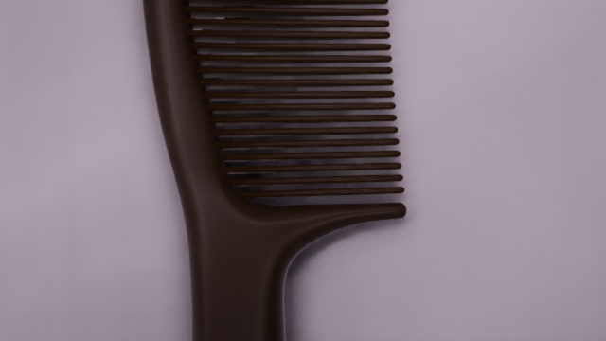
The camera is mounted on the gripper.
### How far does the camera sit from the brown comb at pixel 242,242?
12.4 cm.

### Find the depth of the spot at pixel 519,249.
13.7 cm.

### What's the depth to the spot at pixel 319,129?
13.2 cm.

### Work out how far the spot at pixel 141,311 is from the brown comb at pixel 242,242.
2.7 cm.

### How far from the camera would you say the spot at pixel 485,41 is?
14.0 cm.

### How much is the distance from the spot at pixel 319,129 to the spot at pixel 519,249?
4.9 cm.

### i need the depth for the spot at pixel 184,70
12.8 cm.

